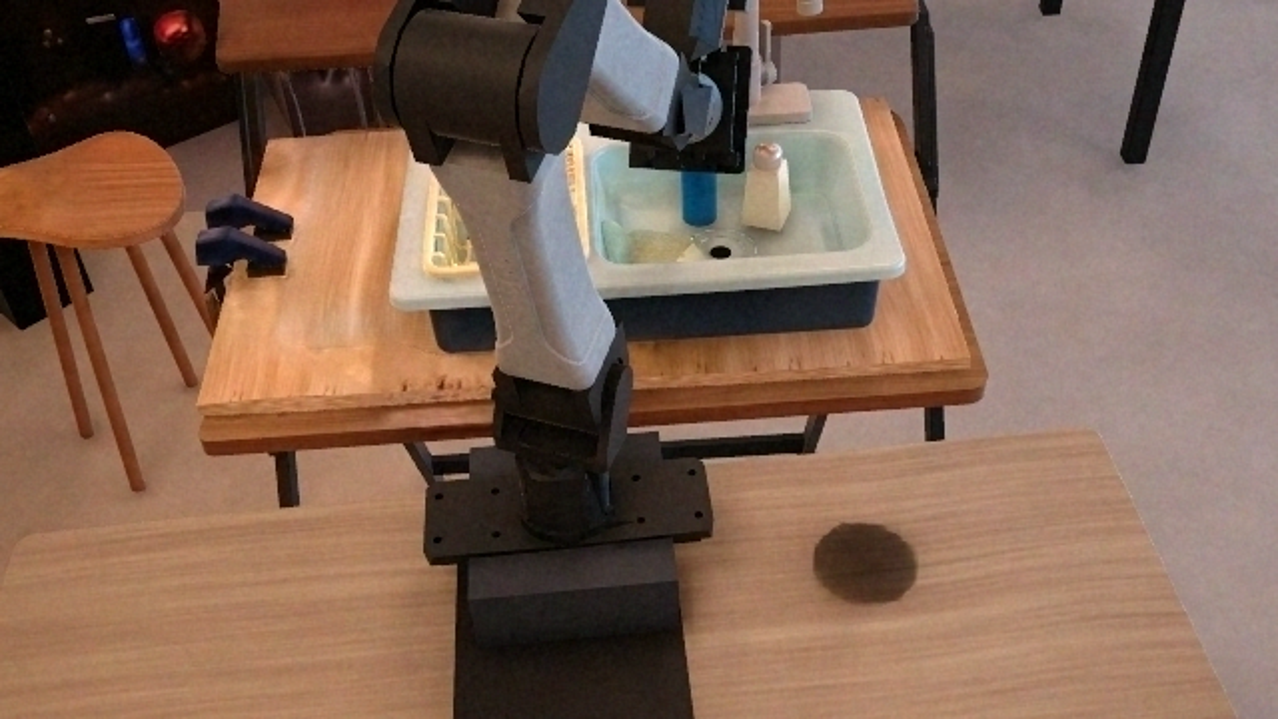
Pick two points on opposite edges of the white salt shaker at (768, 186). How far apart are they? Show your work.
Physical size ~ 7.8 cm
Endpoints: (764, 227), (773, 141)
Apparent size = sqrt((773 - 764)**2 + (227 - 141)**2) = 86 px
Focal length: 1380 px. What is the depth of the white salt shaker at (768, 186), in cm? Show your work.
Distance from the camera = focal length * physical size / apparent size = 1380 * 7.8 / 86 = 125.2 cm
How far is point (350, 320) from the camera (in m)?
1.18
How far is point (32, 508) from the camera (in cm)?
198.5
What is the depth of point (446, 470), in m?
1.89
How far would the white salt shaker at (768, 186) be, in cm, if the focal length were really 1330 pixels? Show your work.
Distance from the camera = focal length * physical size / apparent size = 1330 * 7.8 / 86 = 120.6 cm
